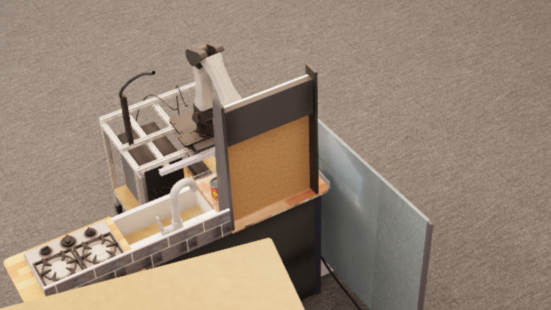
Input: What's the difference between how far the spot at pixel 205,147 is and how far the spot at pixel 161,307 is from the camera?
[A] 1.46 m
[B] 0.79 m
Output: [B]
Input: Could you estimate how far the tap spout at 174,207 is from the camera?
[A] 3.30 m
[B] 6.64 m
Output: [A]
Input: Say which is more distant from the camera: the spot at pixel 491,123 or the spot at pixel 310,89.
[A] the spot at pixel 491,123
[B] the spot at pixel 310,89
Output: [A]
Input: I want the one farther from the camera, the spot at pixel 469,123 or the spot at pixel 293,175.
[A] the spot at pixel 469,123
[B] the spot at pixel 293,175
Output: [A]
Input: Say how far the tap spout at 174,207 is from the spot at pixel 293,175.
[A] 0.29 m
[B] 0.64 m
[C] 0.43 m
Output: [C]
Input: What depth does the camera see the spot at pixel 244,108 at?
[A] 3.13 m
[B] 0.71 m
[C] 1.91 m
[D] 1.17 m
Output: [A]
